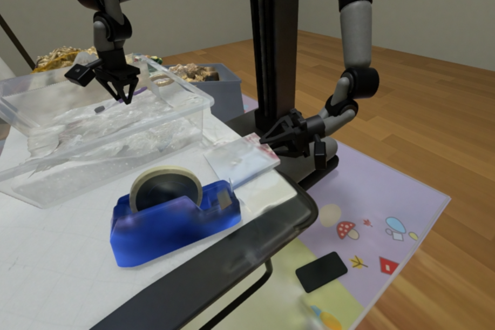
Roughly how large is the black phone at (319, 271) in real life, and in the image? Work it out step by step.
Real size ≈ 14.9 cm
Edge pixels: (300, 282), (342, 260)
Apparent size = √((342 − 300)² + (282 − 260)²) = 47 px
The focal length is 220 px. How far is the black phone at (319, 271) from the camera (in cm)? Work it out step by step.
Distance = focal length × real size ÷ apparent size = 220 × 14.9 ÷ 47 = 69.7 cm
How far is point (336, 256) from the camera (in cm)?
70.4
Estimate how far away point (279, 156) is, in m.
0.811
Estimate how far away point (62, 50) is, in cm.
69.3
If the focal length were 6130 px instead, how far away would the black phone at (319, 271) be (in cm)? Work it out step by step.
Distance = focal length × real size ÷ apparent size = 6130 × 14.9 ÷ 47 = 1943.3 cm
